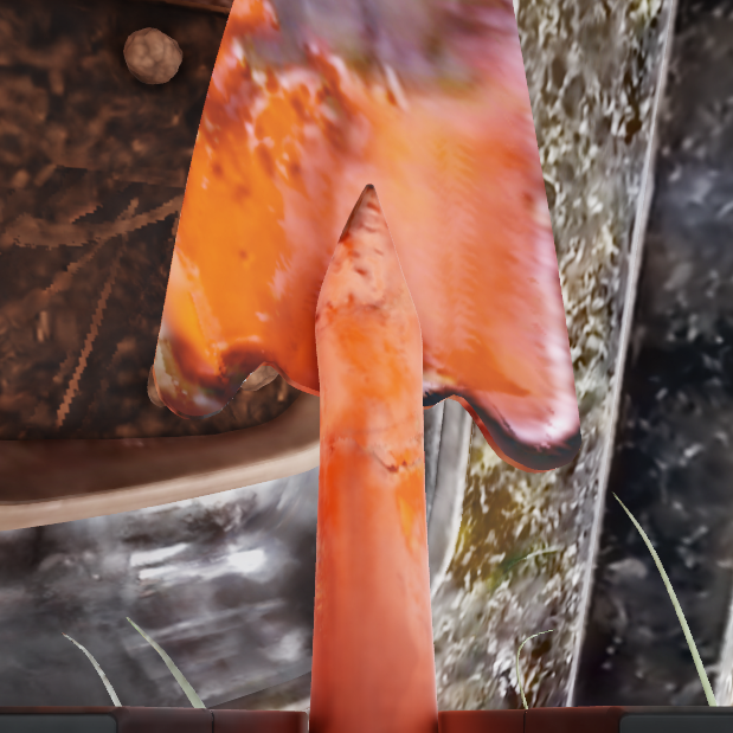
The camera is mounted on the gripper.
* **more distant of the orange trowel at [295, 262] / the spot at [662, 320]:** spot at [662, 320]
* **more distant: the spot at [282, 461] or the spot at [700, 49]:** spot at [700, 49]
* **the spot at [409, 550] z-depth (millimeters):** 111
